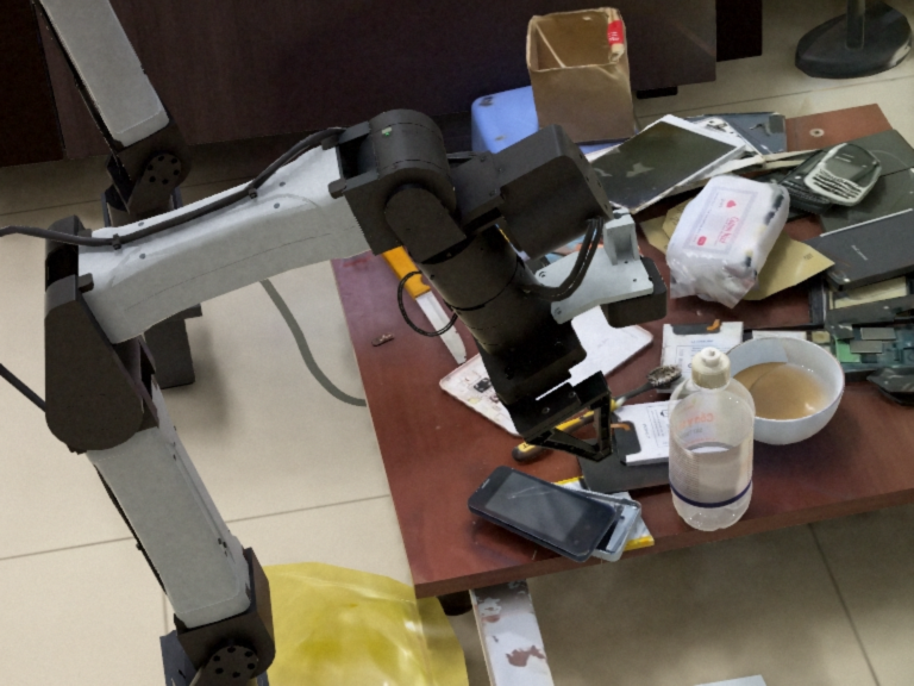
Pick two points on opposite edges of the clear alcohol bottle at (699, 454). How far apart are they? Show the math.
Actual span ≈ 6.8 cm
Edges: (668, 454), (753, 454)
Span in pixels = 753 − 668 = 85 px
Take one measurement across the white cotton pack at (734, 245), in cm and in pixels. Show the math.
Actual span ≈ 8.8 cm
Edges: (678, 223), (766, 257)
Span in pixels = √((766 − 678)² + (257 − 223)²) = 94 px
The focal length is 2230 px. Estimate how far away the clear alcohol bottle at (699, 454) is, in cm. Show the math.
Distance from the camera = focal length × actual span / span in pixels = 2230 × 6.8 / 85 = 178.4 cm
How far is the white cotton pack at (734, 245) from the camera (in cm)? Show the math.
Distance from the camera = focal length × actual span / span in pixels = 2230 × 8.8 / 94 = 208.8 cm
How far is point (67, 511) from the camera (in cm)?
214.7
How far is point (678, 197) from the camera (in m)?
2.203
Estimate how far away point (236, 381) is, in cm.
228.7
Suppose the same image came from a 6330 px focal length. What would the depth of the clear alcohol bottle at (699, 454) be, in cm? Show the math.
Distance from the camera = focal length × actual span / span in pixels = 6330 × 6.8 / 85 = 506.4 cm
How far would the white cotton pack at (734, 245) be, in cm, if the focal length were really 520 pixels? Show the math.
Distance from the camera = focal length × actual span / span in pixels = 520 × 8.8 / 94 = 48.7 cm
